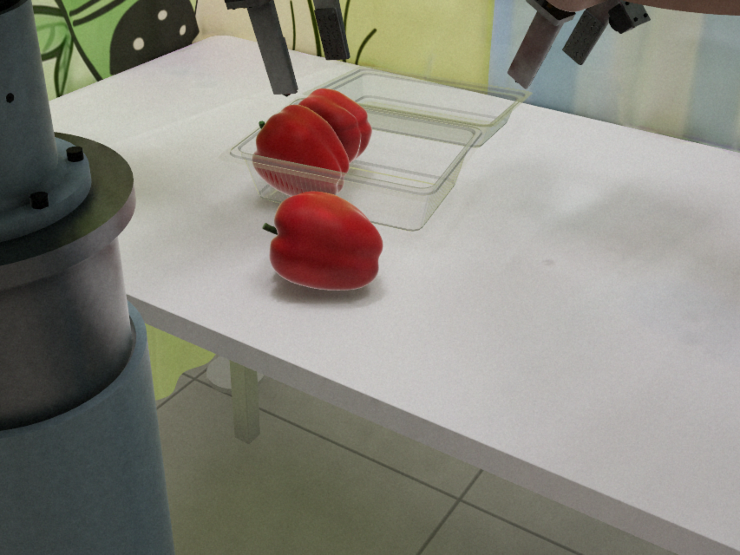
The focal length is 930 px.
> Range to the red pepper at (351, 244)?
roughly 773 mm
> From the camera's viewpoint, is pixel (649, 545) closer in than pixel (277, 382)? Yes or no?
yes
> Compute the depth of pixel (428, 458) in camera coordinates.
roughly 1704 mm
> Is distance camera to pixel (156, 523) smaller than 300 mm? Yes or no?
no
> Between pixel (55, 428) and pixel (594, 540), which is nearer the lens?
pixel (55, 428)
